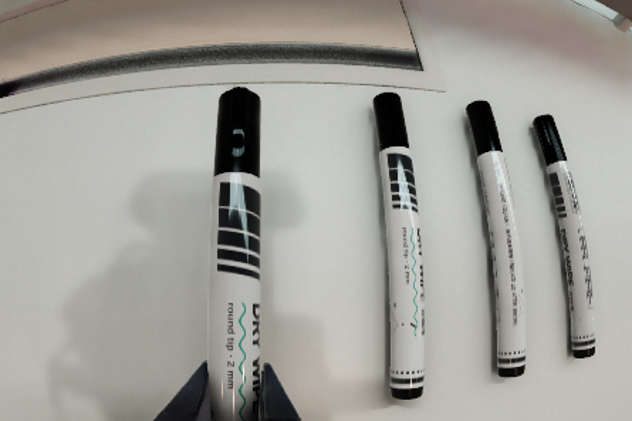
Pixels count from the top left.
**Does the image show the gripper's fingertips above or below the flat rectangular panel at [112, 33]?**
In the image, the gripper's fingertips are below the flat rectangular panel at [112, 33].

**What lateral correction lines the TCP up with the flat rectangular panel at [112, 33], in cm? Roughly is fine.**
My estimate is 9 cm left.

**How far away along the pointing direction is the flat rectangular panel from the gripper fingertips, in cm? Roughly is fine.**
Roughly 15 cm.

